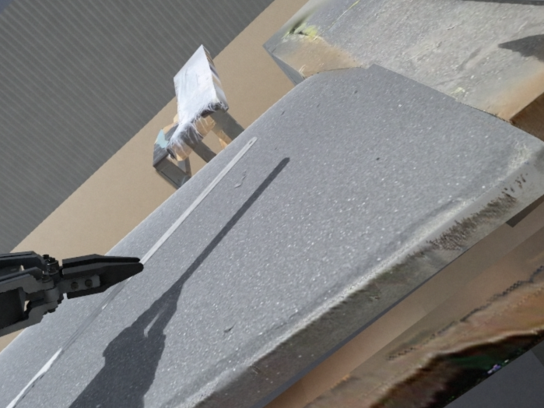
(1) Depth reading at the spot at (5, 329) in m?
Solution: 0.317 metres.
(2) Which has the larger depth value, the spot at (15, 330) or the spot at (408, 26)?
Solution: The spot at (408, 26).
(3) Tell me which of the spot at (297, 65) and the spot at (503, 229) is more distant from the lens.
Solution: The spot at (297, 65).
(4) So how far away from us is the spot at (310, 380) in this picture in m?
Solution: 0.331 metres.
